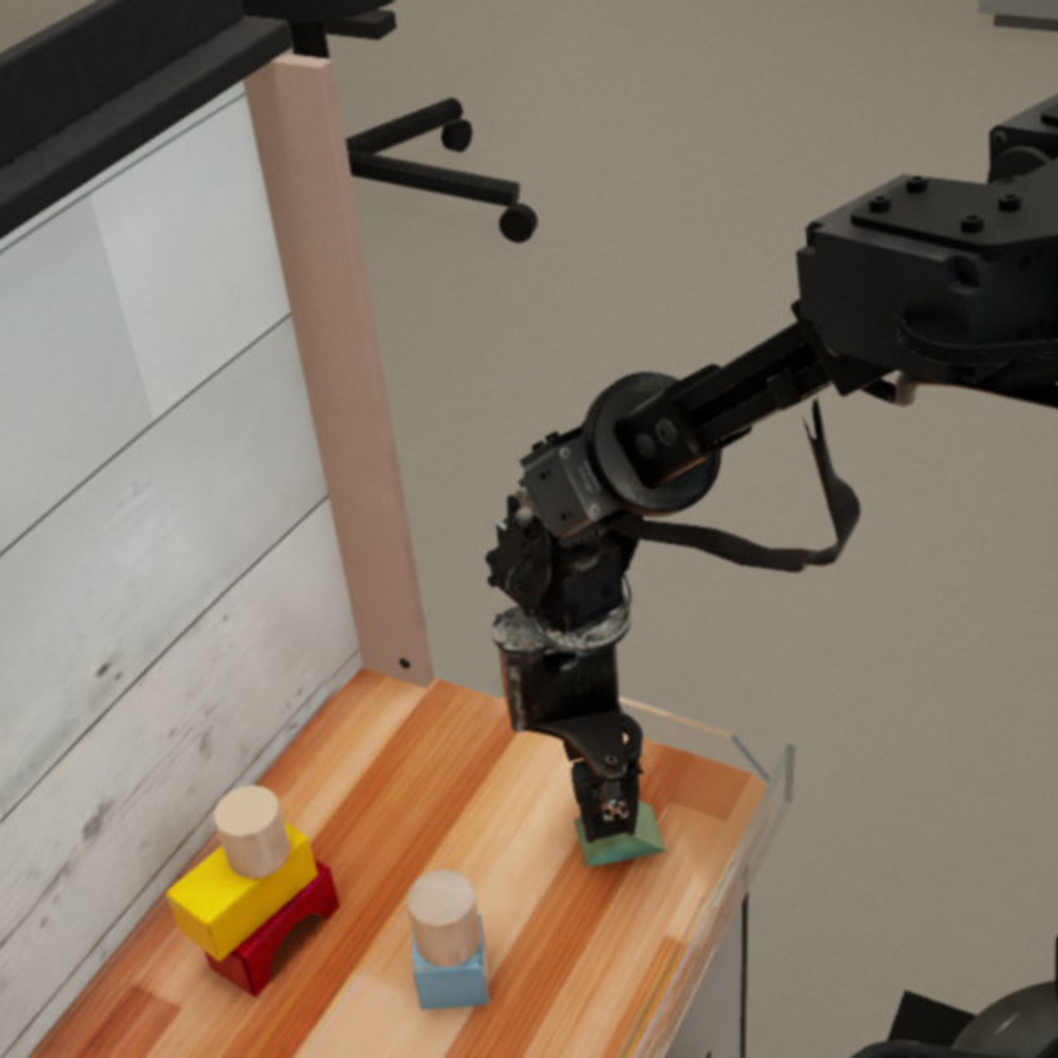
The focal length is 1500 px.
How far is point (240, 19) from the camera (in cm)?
62.3
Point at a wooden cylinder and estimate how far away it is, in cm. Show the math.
Position in the image: (255, 814)
Edges: (239, 788), (265, 875)
Apparent size = sqrt((265 - 239)^2 + (875 - 788)^2) = 91 px
True size: about 4.0 cm
Distance from the camera = focal length * true size / apparent size = 1500 * 4.0 / 91 = 65.9 cm
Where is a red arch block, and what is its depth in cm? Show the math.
Position in the image: (248, 956)
Edges: (225, 977), (335, 887)
Apparent size = sqrt((335 - 225)^2 + (977 - 887)^2) = 142 px
True size: about 6.4 cm
Distance from the camera = focal length * true size / apparent size = 1500 * 6.4 / 142 = 67.6 cm
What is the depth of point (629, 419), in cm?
49.9
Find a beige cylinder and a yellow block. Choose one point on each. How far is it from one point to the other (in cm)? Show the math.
Beige cylinder: at (438, 938), depth: about 63.6 cm
Yellow block: at (232, 915), depth: about 65.6 cm
Gap in the image plane: about 9.1 cm
Depth gap = 65.6 - 63.6 = 2.0 cm
Distance = sqrt(gap in the image plane^2 + depth gap^2) = sqrt(9.1^2 + 2.0^2) = 9.3 cm
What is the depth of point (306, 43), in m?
2.244
